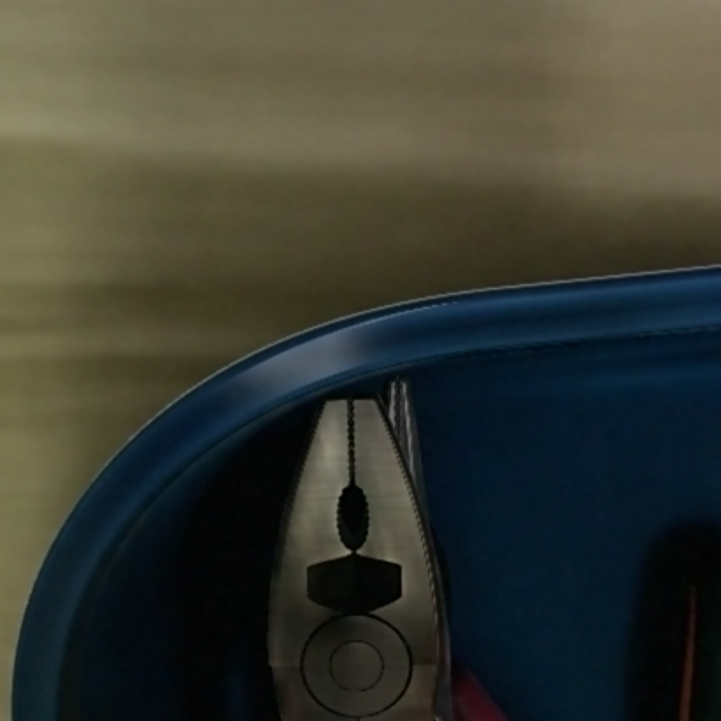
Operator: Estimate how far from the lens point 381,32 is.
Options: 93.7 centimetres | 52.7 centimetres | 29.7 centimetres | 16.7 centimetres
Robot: 16.7 centimetres
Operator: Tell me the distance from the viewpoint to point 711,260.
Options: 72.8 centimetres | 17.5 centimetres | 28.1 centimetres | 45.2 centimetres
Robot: 17.5 centimetres
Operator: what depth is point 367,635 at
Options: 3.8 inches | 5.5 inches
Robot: 5.5 inches
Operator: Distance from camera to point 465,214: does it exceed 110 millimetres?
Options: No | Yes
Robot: Yes
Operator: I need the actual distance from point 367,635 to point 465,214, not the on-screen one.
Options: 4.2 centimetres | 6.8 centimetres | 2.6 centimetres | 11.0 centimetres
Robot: 6.8 centimetres
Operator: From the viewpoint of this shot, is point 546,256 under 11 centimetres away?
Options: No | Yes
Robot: No
